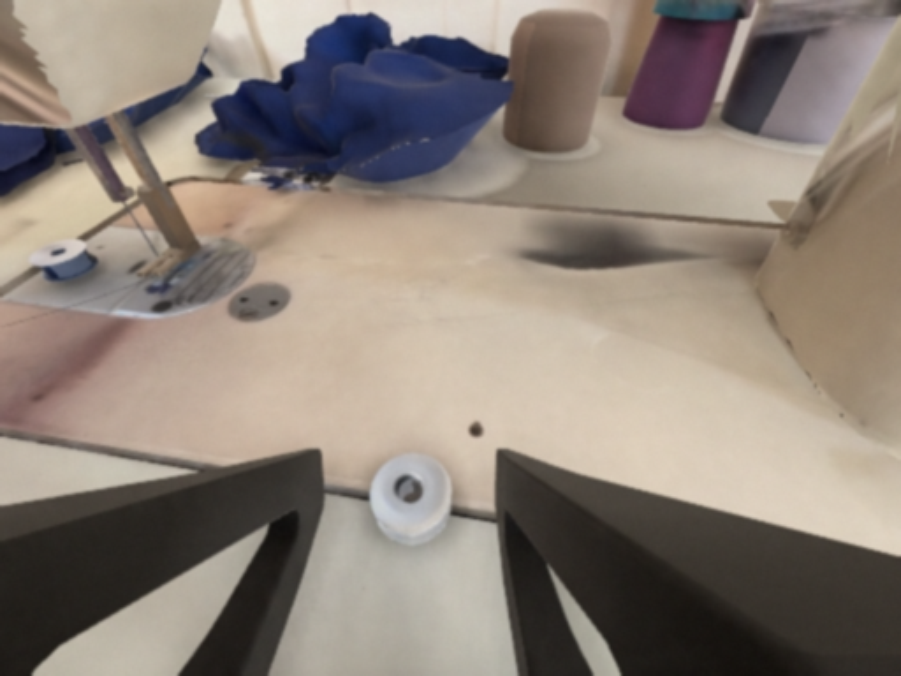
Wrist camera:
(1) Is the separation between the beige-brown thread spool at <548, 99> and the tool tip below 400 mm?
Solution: Yes.
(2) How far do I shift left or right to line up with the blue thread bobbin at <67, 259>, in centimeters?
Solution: Left 15.9 cm.
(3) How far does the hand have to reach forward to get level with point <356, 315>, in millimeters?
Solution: 78 mm.
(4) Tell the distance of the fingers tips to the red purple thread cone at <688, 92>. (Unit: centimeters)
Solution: 35.7 cm.
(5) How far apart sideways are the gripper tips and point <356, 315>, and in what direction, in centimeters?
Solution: Left 3.0 cm.
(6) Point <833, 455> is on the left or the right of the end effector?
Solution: Right.
